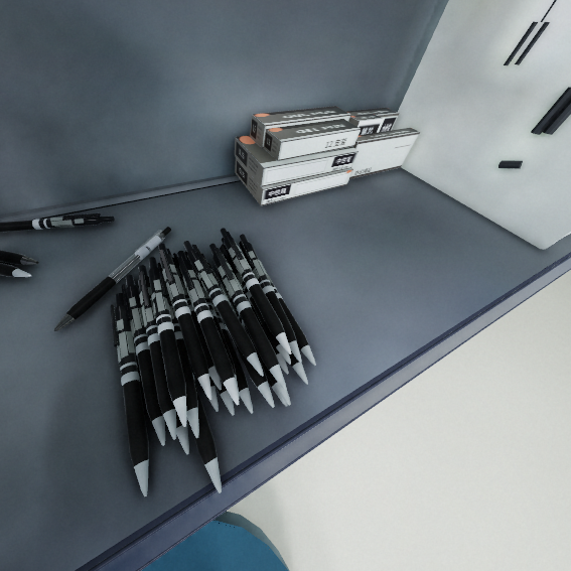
As the crow flies, the pen box at <308, 116> to the black pen at <221, 355> is 32.7 cm.
Comparing the black pen at <221, 355> and pixel <512, 29>, the more distant object is pixel <512, 29>.
In the real scene, pixel <107, 469> and pixel <191, 544> are separated by 70.7 cm, point to point.
Looking through the camera, the pen box at <308, 116> is about 30.4 cm away.
Pixel <217, 551> lies at roughly 63.1 cm from the camera.
Comparing pixel <125, 435> with pixel <191, 544>, the nearer to the camera is pixel <125, 435>.
The depth of pixel <107, 469> is 14.1 cm.
Relative to the camera, pixel <487, 302> sits at a depth of 27.9 cm.
